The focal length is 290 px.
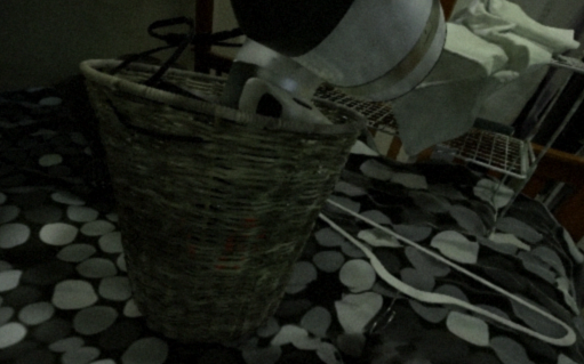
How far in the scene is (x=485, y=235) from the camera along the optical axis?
0.673 m

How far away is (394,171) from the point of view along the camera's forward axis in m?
0.830

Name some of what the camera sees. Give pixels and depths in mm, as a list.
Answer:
- wire shelf [580, 67]: 501 mm
- white wire rack [512, 199]: 604 mm
- white clothes hanger [439, 298]: 434 mm
- wicker basket [167, 294]: 282 mm

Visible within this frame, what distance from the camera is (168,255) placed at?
0.251 m

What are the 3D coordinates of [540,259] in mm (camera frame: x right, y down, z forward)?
(489, 156, 609)

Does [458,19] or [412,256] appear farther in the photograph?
[458,19]

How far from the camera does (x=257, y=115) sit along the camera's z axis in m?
0.197

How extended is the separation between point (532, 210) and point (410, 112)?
0.489 metres

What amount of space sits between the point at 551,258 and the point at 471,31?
50.3 centimetres

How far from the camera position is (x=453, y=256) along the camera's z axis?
0.554m

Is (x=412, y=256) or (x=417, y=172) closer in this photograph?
(x=412, y=256)

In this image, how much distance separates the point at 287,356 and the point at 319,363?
0.039 meters

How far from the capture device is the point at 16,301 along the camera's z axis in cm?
29.9

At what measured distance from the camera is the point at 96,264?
0.377m

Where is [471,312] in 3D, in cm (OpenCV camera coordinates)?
(26.1, 19.3, 44.1)

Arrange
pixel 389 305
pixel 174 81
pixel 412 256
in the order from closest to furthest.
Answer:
1. pixel 174 81
2. pixel 389 305
3. pixel 412 256

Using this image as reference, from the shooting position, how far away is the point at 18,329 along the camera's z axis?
27.9cm

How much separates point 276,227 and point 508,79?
0.472 meters
